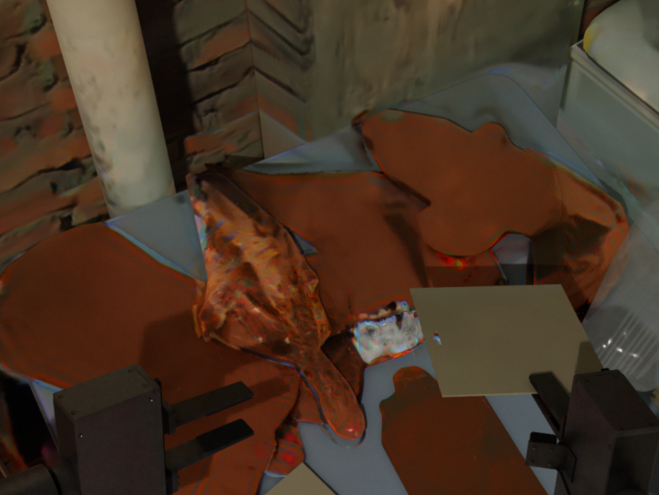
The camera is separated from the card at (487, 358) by 123 centimetres.
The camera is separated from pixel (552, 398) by 116 centimetres.
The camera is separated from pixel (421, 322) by 129 centimetres.
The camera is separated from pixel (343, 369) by 149 centimetres.
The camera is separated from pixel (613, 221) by 160 centimetres.
